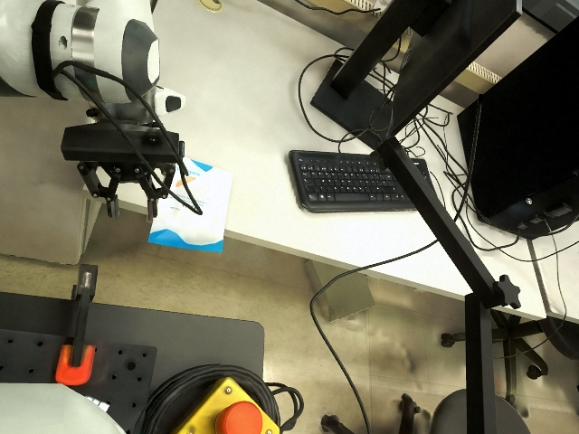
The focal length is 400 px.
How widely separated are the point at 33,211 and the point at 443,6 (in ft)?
3.509

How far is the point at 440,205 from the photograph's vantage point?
53.0cm

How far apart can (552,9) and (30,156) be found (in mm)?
1415

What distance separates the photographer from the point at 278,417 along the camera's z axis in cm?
49.0

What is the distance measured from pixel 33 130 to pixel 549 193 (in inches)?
46.96

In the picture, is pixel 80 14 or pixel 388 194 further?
pixel 388 194

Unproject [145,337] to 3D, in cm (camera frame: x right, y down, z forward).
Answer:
(-16.7, 14.0, 47.5)

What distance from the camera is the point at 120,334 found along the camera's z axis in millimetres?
465

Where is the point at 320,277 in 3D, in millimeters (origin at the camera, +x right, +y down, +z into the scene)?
(127, 243, 1620)

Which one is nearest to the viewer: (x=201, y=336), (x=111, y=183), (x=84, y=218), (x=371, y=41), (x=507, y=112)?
(x=201, y=336)

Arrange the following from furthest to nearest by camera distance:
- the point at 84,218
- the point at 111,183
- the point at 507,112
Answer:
the point at 507,112, the point at 84,218, the point at 111,183

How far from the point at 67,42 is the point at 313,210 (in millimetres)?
598

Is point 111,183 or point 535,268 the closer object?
point 111,183

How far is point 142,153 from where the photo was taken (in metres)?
0.511

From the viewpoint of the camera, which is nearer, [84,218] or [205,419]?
[205,419]

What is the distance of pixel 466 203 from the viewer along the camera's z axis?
1209mm

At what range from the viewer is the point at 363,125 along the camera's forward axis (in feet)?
3.696

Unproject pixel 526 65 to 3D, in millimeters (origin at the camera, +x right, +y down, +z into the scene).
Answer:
(714, -457, 1184)

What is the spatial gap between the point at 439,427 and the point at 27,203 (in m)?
1.204

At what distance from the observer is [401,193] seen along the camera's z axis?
3.496 ft

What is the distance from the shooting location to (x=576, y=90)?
1.009 m

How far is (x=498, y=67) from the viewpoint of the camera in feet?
4.435

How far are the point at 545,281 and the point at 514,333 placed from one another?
0.732 m
